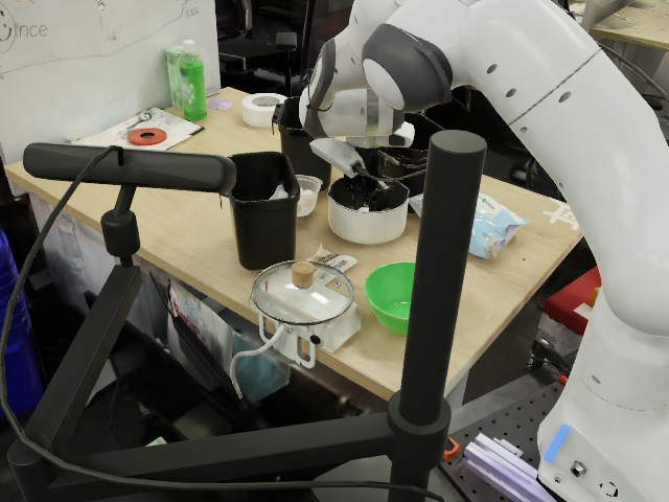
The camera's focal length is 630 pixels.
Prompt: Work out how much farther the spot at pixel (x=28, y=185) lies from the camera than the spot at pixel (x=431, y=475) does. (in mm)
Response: 582 mm

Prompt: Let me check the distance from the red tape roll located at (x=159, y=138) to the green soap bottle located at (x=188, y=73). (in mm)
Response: 200 mm

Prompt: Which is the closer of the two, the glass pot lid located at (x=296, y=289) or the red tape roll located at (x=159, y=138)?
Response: the glass pot lid

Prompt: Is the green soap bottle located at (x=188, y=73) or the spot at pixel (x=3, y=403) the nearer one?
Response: the spot at pixel (x=3, y=403)

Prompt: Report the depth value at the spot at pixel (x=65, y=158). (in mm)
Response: 516 mm

